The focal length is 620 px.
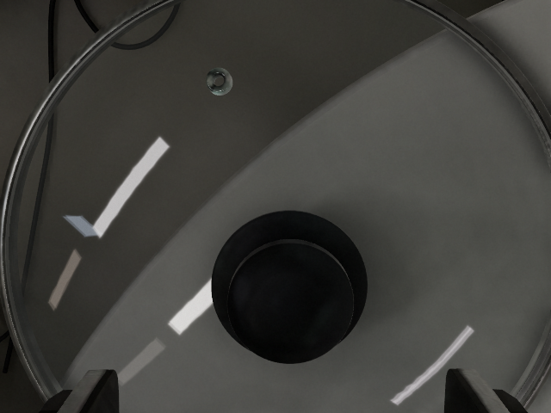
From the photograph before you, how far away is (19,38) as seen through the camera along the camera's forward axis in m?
0.99

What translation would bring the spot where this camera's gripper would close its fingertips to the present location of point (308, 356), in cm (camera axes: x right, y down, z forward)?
(1.0, 0.6, 5.2)

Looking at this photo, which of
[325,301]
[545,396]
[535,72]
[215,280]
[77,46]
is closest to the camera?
[325,301]

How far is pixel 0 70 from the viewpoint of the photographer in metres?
1.00

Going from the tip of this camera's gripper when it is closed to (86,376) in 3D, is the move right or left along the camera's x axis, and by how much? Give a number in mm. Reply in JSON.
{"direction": "left", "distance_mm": 47}

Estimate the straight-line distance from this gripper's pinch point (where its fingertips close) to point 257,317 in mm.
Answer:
48

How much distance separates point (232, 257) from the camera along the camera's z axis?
0.773 ft

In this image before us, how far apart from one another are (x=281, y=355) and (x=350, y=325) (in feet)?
0.11

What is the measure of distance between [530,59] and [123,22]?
167mm

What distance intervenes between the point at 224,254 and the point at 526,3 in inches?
6.31

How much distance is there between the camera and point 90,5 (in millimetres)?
978

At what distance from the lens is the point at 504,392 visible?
148 mm

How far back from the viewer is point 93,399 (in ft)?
0.45

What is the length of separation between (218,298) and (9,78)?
0.89m

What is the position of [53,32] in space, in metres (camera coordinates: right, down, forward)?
(-0.352, -0.277, 0.985)

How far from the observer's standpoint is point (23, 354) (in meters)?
0.27

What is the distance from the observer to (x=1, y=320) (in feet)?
3.53

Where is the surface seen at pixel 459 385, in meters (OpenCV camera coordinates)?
(0.043, 0.042, 0.145)

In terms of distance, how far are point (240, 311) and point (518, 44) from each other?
6.26 inches

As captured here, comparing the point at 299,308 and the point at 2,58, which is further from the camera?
the point at 2,58

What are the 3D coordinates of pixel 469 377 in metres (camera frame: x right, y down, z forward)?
(0.046, 0.041, 0.147)

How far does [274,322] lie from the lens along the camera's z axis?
0.22 metres

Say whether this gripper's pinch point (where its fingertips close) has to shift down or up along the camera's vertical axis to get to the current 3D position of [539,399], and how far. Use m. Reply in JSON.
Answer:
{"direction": "down", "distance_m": 0.041}

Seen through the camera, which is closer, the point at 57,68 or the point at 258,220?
the point at 258,220

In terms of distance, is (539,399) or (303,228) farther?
(539,399)

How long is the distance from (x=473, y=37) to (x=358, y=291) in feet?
0.37

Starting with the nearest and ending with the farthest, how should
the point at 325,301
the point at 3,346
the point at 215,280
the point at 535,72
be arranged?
1. the point at 325,301
2. the point at 215,280
3. the point at 535,72
4. the point at 3,346
